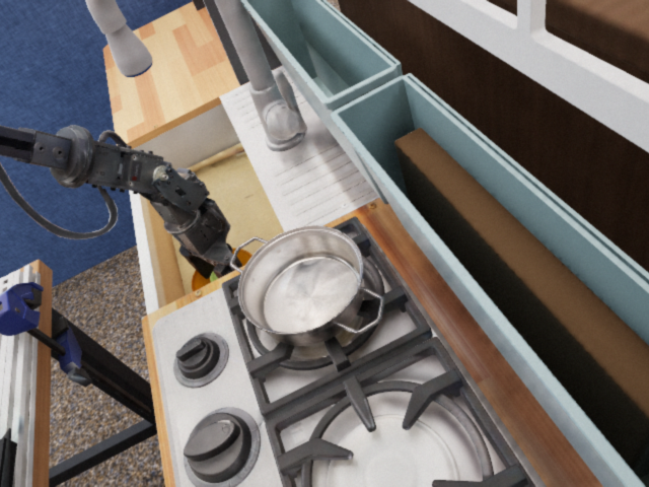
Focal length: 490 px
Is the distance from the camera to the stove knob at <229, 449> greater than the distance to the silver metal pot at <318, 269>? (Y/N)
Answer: N
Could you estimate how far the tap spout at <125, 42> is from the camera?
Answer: 18.4 inches
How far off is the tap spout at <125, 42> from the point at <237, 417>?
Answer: 14.3 inches
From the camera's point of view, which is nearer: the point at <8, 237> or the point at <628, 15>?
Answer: the point at <628, 15>
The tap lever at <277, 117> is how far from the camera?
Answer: 20.3 inches
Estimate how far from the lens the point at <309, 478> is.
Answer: 12.2 inches
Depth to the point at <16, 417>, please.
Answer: 16.2 inches
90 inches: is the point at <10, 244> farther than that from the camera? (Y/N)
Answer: N
